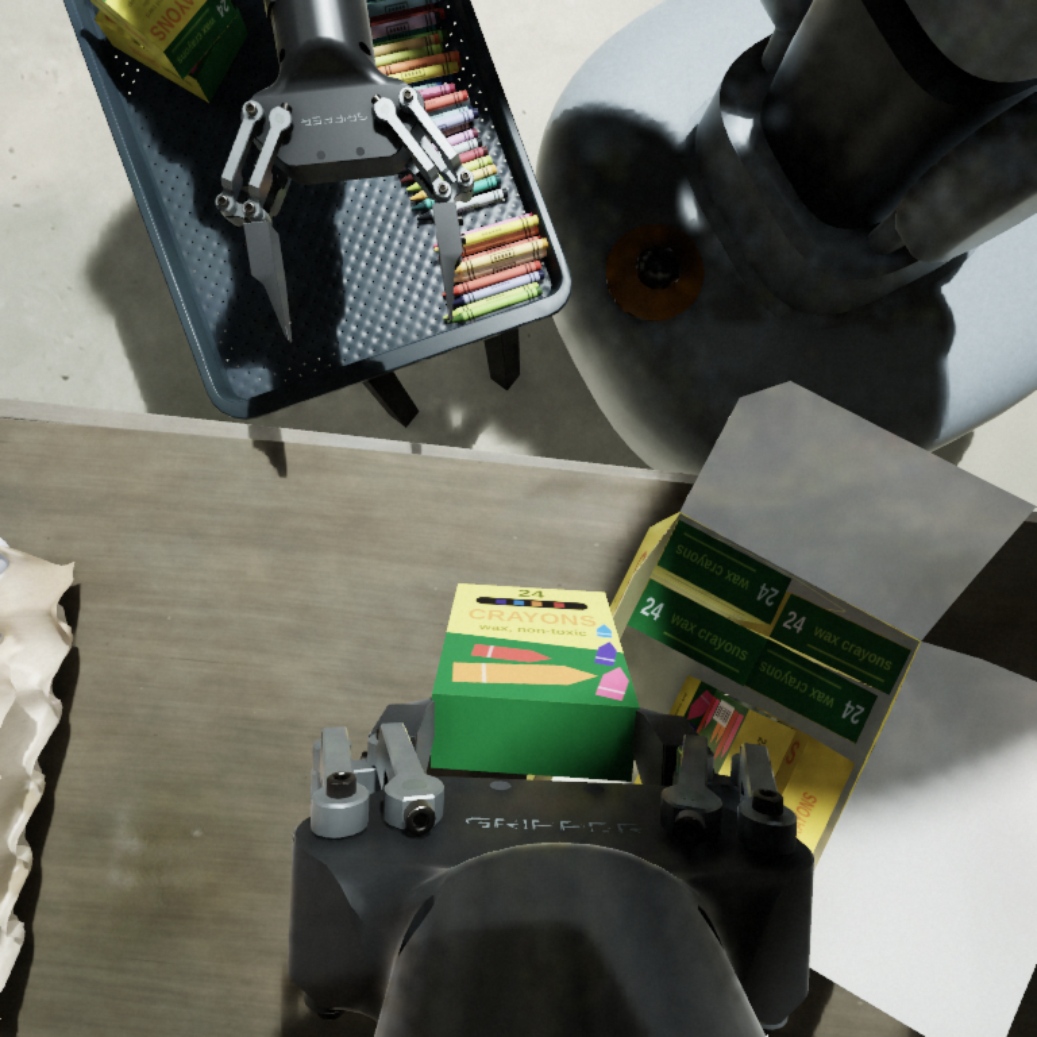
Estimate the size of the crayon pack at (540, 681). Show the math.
Actual span ≈ 6.8 cm
Edges: (436, 674), (632, 688)
Span in the image = √((632 - 436)² + (688 - 674)²) = 196 px
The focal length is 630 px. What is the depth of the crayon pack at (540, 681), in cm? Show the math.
Depth = focal length · actual span / span in the image = 630 · 6.8 / 196 = 21.9 cm
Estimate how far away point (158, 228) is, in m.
0.50
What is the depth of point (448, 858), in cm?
10.5
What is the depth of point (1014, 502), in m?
0.29
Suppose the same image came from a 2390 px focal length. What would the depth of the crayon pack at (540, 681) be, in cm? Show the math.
Depth = focal length · actual span / span in the image = 2390 · 6.8 / 196 = 82.9 cm
